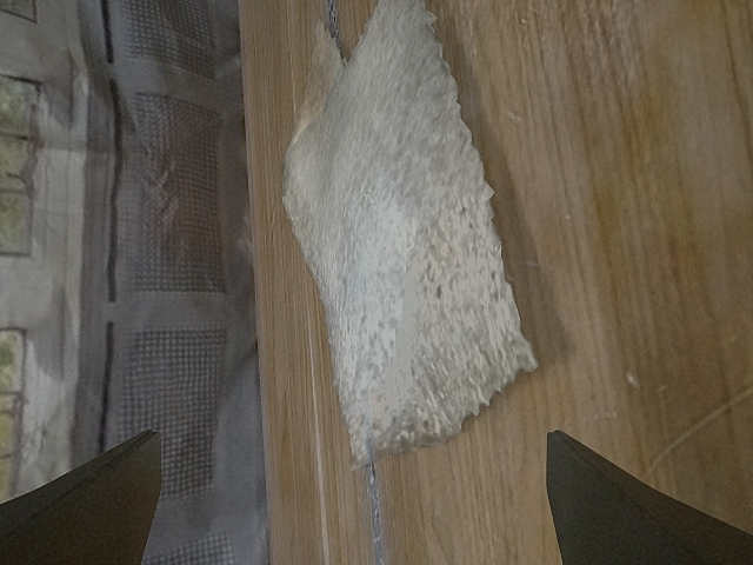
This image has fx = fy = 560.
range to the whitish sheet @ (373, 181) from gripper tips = 0.229 meters.
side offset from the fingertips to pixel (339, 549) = 0.025 meters left.
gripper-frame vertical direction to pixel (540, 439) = Down.
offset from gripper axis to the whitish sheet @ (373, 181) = 0.003 meters right, then 0.079 meters up.
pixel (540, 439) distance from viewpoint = 0.247 meters.
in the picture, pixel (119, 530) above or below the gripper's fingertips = Below.
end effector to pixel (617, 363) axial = 0.102 meters.
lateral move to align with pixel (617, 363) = 0.095 meters right.
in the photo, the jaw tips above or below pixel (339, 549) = Above.
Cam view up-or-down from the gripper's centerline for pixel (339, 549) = Down.
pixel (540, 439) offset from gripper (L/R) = 0.077 meters right.
